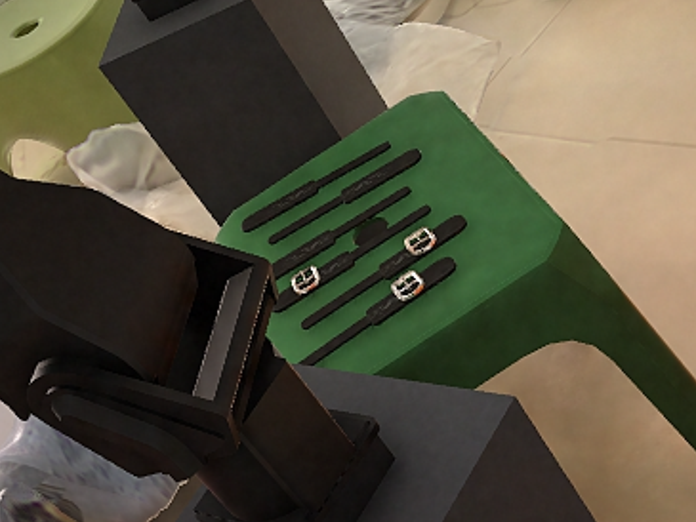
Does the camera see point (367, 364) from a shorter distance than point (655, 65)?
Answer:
yes
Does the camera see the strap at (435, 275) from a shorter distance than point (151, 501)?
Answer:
yes
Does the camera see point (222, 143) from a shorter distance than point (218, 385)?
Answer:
no
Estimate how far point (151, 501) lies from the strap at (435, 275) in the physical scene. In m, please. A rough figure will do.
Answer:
0.47
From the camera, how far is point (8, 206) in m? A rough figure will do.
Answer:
0.48
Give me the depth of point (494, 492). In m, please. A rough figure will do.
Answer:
0.55
